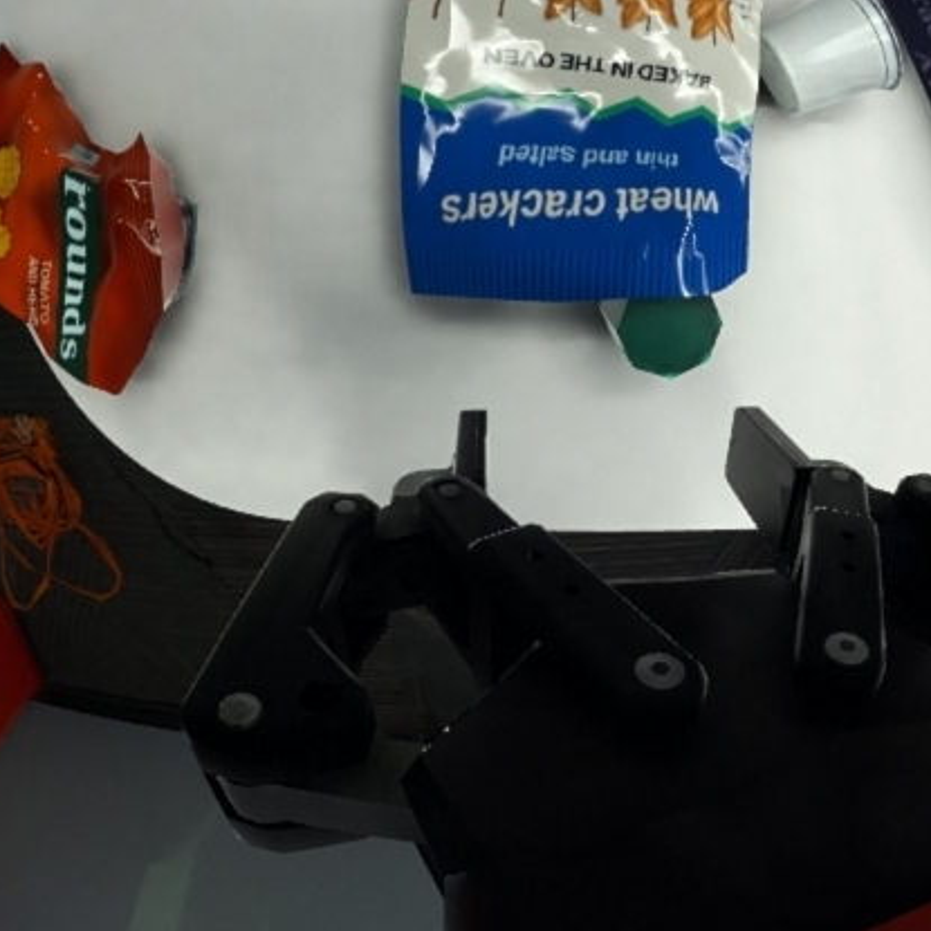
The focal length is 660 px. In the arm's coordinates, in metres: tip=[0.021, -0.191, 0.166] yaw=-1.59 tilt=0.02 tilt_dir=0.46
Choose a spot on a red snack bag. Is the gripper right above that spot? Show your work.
Red snack bag: at (28, 185)
Where the gripper would land: (563, 321)
Gap right in the picture ≈ -0.224 m
Gap up in the picture ≈ 0.072 m
Picture right, in the arm's axes = (cos(yaw), sin(yaw)) = (cos(-1.59), sin(-1.59)) = (-0.019, -1.000)
Picture up, in the arm's axes = (-sin(yaw), cos(yaw)) = (1.000, -0.019)
Move = gap right × picture right + gap up × picture up = -0.224 × (-0.019, -1.000) + 0.072 × (1.000, -0.019) = (0.076, 0.223) m
Goal = tip + move = (0.021, -0.191) + (0.076, 0.223) = (0.097, 0.032) m
Distance to move = √(0.076² + 0.223²) = 0.236 m
Lined up (within 0.02 m)? 0.236 ≥ 0.02, so no
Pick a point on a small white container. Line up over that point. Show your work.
Small white container: at (853, 37)
Where the gripper would land: (563, 321)
Gap right in the picture ≈ 0.101 m
Gap up in the picture ≈ 0.123 m
Picture right, in the arm's axes = (cos(yaw), sin(yaw)) = (cos(-1.59), sin(-1.59)) = (-0.019, -1.000)
Picture up, in the arm's axes = (-sin(yaw), cos(yaw)) = (1.000, -0.019)
Move = gap right × picture right + gap up × picture up = 0.101 × (-0.019, -1.000) + 0.123 × (1.000, -0.019) = (0.121, -0.103) m
Goal = tip + move = (0.021, -0.191) + (0.121, -0.103) = (0.142, -0.294) m
Distance to move = √(0.121² + (-0.103)²) = 0.159 m
Lined up already (within 0.02 m)? 0.159 ≥ 0.02, so no
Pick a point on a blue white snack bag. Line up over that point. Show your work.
Blue white snack bag: at (649, 30)
Where the gripper would land: (563, 321)
Gap right in the picture ≈ 0.026 m
Gap up in the picture ≈ 0.117 m
Picture right, in the arm's axes = (cos(yaw), sin(yaw)) = (cos(-1.59), sin(-1.59)) = (-0.019, -1.000)
Picture up, in the arm's axes = (-sin(yaw), cos(yaw)) = (1.000, -0.019)
Move = gap right × picture right + gap up × picture up = 0.026 × (-0.019, -1.000) + 0.117 × (1.000, -0.019) = (0.117, -0.028) m
Goal = tip + move = (0.021, -0.191) + (0.117, -0.028) = (0.138, -0.219) m
Distance to move = √(0.117² + (-0.028)²) = 0.120 m
Lined up already (within 0.02 m)? 0.120 ≥ 0.02, so no
